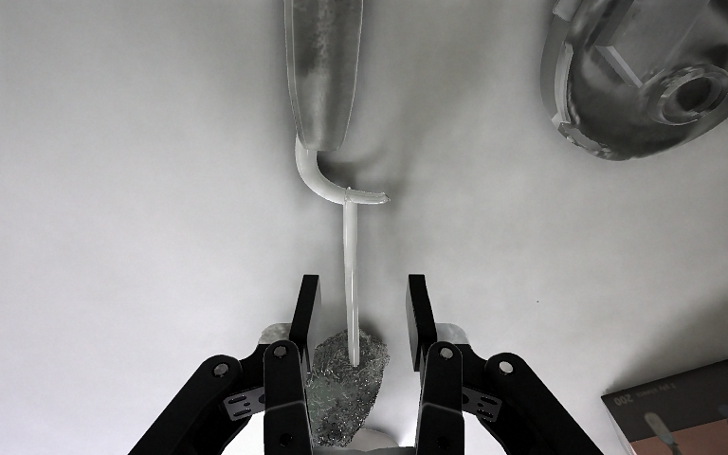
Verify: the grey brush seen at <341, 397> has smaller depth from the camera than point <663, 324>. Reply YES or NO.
YES
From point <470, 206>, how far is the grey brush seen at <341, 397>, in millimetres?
Around 138mm, point to point.
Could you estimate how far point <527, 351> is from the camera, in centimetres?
Its depth is about 25cm.
